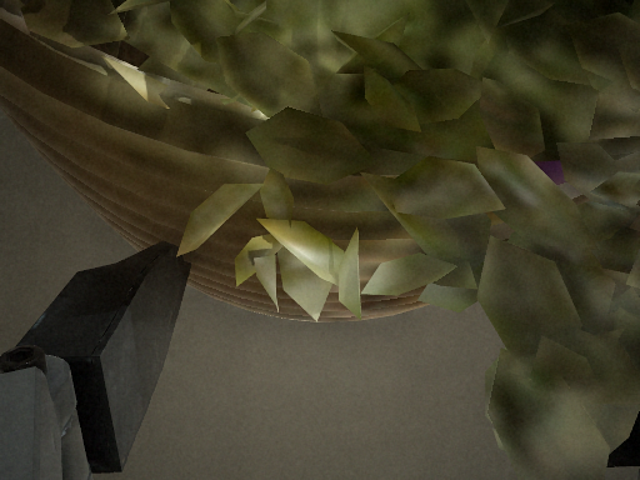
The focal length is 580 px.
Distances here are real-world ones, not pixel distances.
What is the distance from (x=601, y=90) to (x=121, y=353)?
7.2 centimetres

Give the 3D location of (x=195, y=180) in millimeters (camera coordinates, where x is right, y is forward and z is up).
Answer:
(-18, 83, 8)

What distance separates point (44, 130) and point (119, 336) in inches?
1.51

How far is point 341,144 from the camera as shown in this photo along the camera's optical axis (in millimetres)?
63

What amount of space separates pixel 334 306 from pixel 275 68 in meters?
0.08

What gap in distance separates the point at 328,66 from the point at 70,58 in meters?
0.04

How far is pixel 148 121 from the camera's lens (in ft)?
0.25

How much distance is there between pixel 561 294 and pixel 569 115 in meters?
0.03

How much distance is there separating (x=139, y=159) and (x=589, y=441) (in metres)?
0.07

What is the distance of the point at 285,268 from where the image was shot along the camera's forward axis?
0.06m

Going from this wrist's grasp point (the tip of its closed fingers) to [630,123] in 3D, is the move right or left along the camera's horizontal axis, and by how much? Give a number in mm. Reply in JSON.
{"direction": "right", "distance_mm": 28}

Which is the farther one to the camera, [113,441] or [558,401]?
[113,441]

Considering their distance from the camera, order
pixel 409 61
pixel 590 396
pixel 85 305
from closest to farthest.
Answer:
pixel 590 396, pixel 409 61, pixel 85 305

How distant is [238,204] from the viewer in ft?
0.20

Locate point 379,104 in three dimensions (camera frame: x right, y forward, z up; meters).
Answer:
(0.007, 0.070, 0.016)

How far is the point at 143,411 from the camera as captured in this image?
9.6 centimetres

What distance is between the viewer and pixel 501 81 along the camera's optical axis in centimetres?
7.2

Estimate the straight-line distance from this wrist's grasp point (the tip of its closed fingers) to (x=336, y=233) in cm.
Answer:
4.7

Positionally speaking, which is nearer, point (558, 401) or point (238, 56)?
point (558, 401)

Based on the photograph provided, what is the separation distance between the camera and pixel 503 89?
70mm

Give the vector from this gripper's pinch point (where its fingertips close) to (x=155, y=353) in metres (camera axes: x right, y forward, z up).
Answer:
(-0.035, -0.036, -0.021)

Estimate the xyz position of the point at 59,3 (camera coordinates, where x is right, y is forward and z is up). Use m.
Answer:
(-0.037, 0.082, 0.033)

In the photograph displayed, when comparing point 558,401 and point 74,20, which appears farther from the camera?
point 74,20

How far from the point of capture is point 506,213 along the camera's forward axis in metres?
0.06

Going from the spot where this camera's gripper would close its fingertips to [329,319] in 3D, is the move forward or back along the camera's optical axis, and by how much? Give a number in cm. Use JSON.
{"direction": "forward", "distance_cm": 2.8}

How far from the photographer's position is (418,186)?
0.06m

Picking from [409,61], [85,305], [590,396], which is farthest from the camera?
[85,305]
